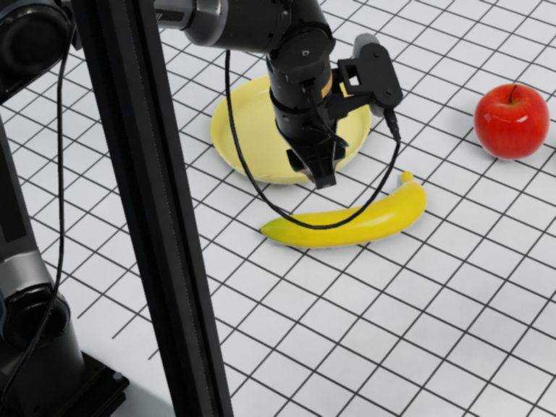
Q1. Say how far the point at x=357, y=1 is from the point at x=37, y=362. Measure in meters. Digits only.
A1. 0.71

Q2. Say how far the point at x=447, y=395 is from the point at x=336, y=244. Measure in meters. Digits only.
A2. 0.21

Q3. Say how far the point at x=233, y=222 is from the point at x=153, y=89. Measure in meters. Digits only.
A3. 0.65

Q4. For the point at x=40, y=210 and the point at x=153, y=89, how much farther from the camera is the first, in meters? Digits only.
A4. 0.68

Q5. Am I right that the point at x=357, y=1 is closer to the camera than the point at x=37, y=362, or not? True or false?
A5. false

